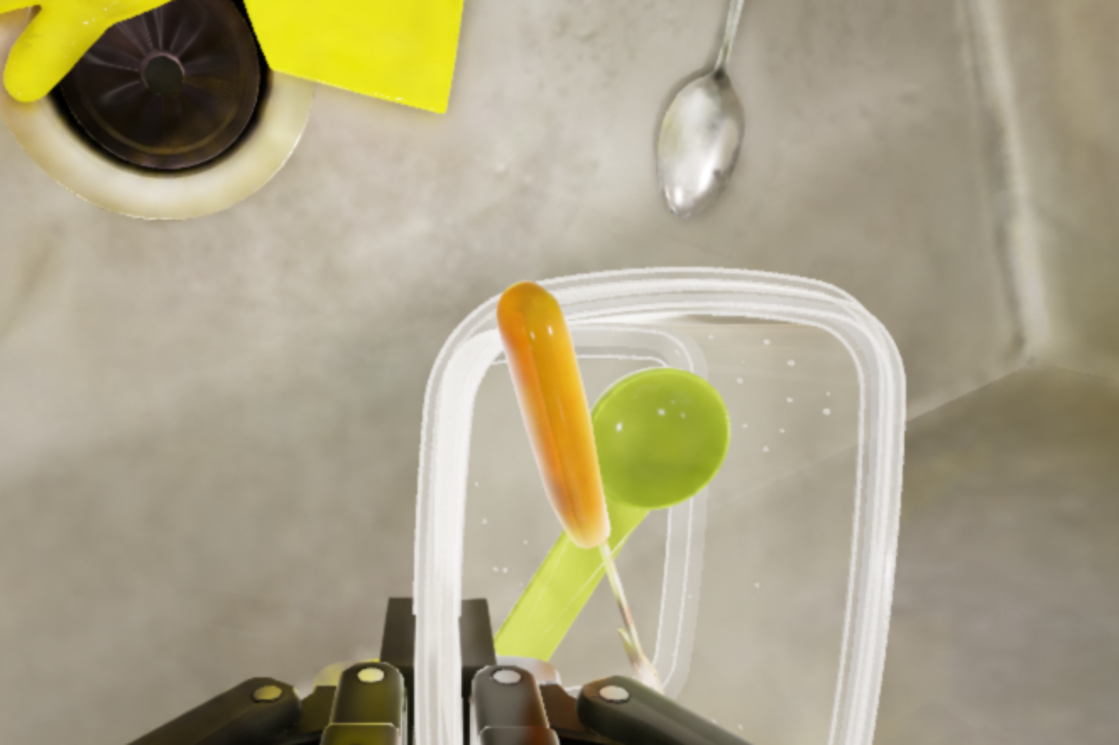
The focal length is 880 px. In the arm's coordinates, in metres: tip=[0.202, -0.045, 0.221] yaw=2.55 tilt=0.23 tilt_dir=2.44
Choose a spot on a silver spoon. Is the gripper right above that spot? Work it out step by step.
Silver spoon: at (704, 169)
Where the gripper would land: (337, 434)
Offset right in the image ~ 0.160 m
Offset up in the image ~ 0.113 m
Image right, in the arm's axes = (cos(yaw), sin(yaw)) = (cos(2.55), sin(2.55)) = (-0.830, 0.558)
Image up, in the arm's axes = (-sin(yaw), cos(yaw)) = (-0.558, -0.830)
Move = offset right * image right + offset up * image up = 0.160 * (-0.830, 0.558) + 0.113 * (-0.558, -0.830) = (-0.196, -0.005) m
New position = tip + move = (0.202, -0.045) + (-0.196, -0.005) = (0.006, -0.050) m
Distance to move = sqrt((-0.196)**2 + (-0.005)**2) = 0.196 m
Lined up (within 0.02 m)? 0.196 >= 0.02, so no
